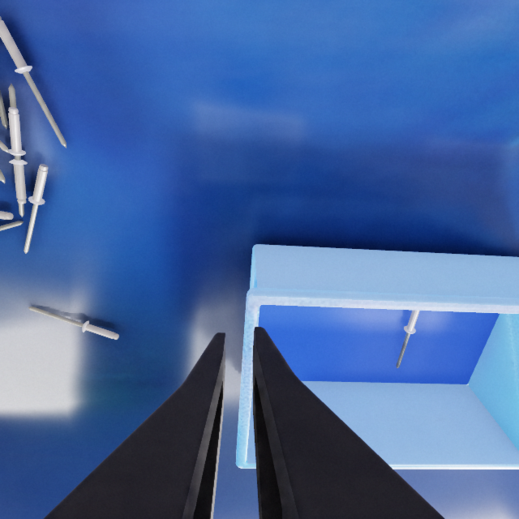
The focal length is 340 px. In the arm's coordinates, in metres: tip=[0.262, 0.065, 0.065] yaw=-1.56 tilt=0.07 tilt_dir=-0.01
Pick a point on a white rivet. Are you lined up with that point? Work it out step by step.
White rivet: pixel (15, 142)
Going straight down, the gripper lands at: (240, 263)
Offset right in the image ≈ -0.090 m
Offset up in the image ≈ 0.054 m
Image right, in the arm's axes = (cos(yaw), sin(yaw)) = (cos(-1.56), sin(-1.56)) = (0.011, -1.000)
Image up, in the arm's axes = (-sin(yaw), cos(yaw)) = (1.000, 0.011)
Move = offset right · image right + offset up · image up = -0.090 · (0.011, -1.000) + 0.054 · (1.000, 0.011) = (0.053, 0.091) m
New position = tip + move = (0.262, 0.065) + (0.053, 0.091) = (0.315, 0.156) m
Distance to move = √(0.053² + 0.091²) = 0.105 m
Lined up (within 0.02 m)? 0.105 ≥ 0.02, so no
